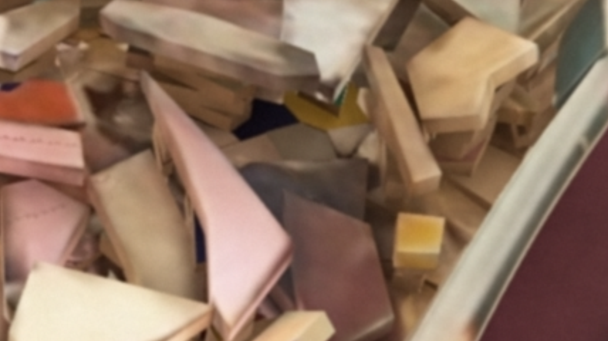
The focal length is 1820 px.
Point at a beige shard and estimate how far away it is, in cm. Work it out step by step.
Position in the image: (242, 61)
Opposite edges: (102, 8), (321, 77)
Apparent size = √((321 − 102)² + (77 − 8)²) = 230 px
True size ≈ 6.0 cm
Distance = focal length × true size ÷ apparent size = 1820 × 6.0 ÷ 230 = 47.5 cm
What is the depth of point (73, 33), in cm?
50.7
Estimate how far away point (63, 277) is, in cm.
39.4
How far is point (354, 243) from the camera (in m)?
0.442
